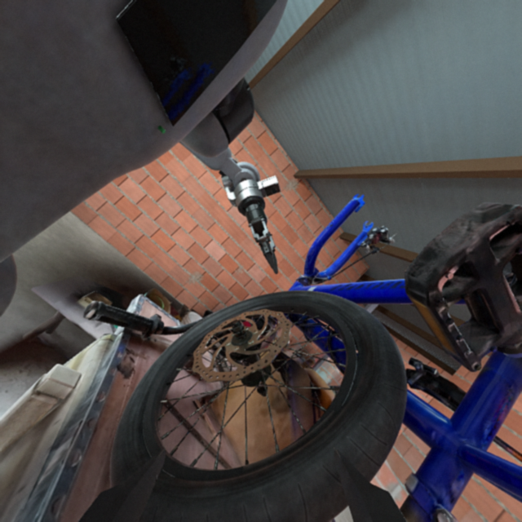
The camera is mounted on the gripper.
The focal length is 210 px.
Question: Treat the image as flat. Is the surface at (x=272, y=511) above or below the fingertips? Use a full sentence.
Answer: The surface at (x=272, y=511) appears below the fingertips in the image.

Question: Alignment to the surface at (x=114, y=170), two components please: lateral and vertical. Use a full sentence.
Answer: The planar move that aligns the end effector with the surface at (x=114, y=170) is 11.0 cm to the left and 18.4 cm up.

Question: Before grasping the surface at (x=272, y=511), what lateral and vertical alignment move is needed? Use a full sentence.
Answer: To center the surface at (x=272, y=511) on the tool axis, the gripper moves 1.5 cm to the right and 6.7 cm down.

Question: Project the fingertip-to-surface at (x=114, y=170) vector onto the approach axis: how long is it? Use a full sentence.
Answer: Counting only the direction the gripper points, the surface at (x=114, y=170) is ahead of the jaw tips by 2.0 cm.

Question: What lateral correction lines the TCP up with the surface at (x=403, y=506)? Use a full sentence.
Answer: To line the gripper up with the surface at (x=403, y=506), it needs to move 13.3 cm to the right.

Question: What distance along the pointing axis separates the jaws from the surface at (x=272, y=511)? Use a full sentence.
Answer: The forward distance from the fingertips along the tool axis to the surface at (x=272, y=511) is 2.8 cm.

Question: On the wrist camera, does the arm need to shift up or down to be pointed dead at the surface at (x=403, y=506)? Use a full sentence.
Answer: In image space, the end effector points at the surface at (x=403, y=506) after moving down.

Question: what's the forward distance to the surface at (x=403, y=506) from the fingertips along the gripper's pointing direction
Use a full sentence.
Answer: The along-axis distance from the fingertips to the surface at (x=403, y=506) works out to 6.9 cm.

